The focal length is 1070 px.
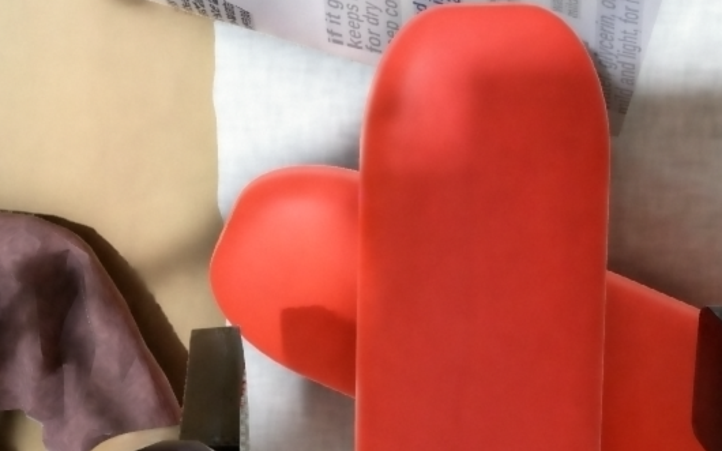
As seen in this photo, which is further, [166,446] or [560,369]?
[560,369]

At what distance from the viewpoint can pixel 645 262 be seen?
21.5 centimetres

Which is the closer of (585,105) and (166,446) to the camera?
(166,446)

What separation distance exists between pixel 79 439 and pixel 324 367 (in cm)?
4.8

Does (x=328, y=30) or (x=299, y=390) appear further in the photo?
(x=299, y=390)

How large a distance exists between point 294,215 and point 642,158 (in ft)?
0.226

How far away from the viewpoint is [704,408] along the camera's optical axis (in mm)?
164

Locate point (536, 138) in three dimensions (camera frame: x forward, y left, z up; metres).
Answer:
(0.164, -0.026, 0.013)

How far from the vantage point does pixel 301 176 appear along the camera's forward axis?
0.189 metres

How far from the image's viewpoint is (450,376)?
0.174 metres

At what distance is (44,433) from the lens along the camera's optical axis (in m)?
0.202

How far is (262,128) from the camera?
20.0 cm

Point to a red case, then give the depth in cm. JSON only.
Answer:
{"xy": [500, 380], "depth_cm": 17.5}

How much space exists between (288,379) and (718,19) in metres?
0.107

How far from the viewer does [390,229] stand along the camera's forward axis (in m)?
0.168

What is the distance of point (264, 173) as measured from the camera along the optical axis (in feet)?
0.640

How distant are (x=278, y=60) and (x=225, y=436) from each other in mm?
90

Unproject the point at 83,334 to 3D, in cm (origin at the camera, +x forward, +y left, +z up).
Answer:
(20.0, 5.3, -2.1)
